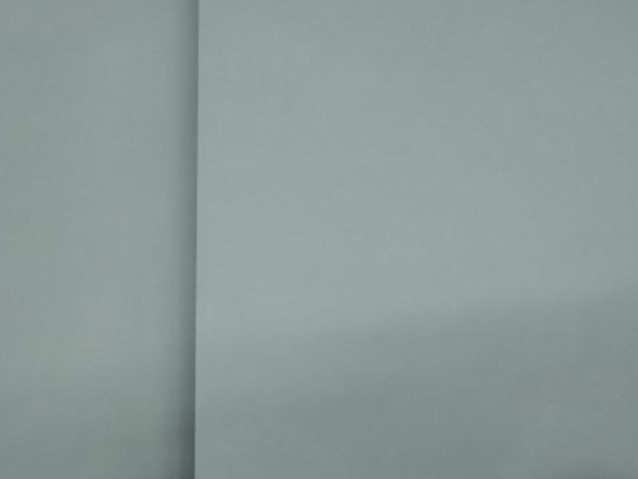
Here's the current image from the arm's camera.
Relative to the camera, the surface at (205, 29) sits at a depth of 0.129m.
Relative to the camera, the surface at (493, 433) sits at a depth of 0.104m.
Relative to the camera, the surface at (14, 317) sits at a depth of 0.118m.
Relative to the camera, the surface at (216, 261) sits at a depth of 0.113m.
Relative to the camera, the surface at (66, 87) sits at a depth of 0.133m.
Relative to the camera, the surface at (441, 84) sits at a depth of 0.126m.
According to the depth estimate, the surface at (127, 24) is 0.137m from the camera.
